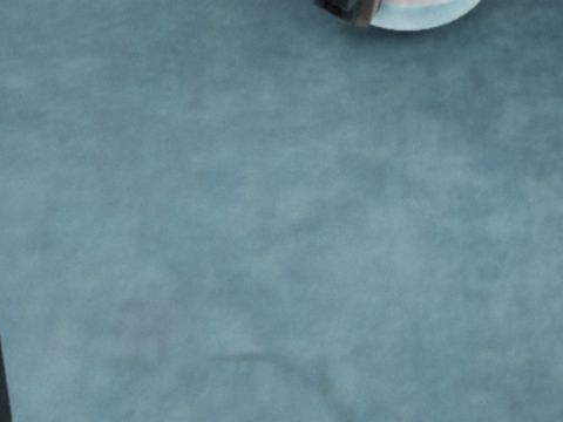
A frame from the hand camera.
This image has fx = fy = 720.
dist the point at (76, 141) to the point at (319, 347)? Answer in inches.

~4.3 in.

How much distance separates the camera from the point at (45, 176)? Answer in inches.

~9.7 in.

does the point at (26, 339) exceed 3.7 in in distance from the camera

Yes.

the depth at the point at (76, 141)? Answer in inches.

~9.8 in.

need distance the point at (316, 174) to the point at (45, 176)
Answer in inches.

~3.7 in.

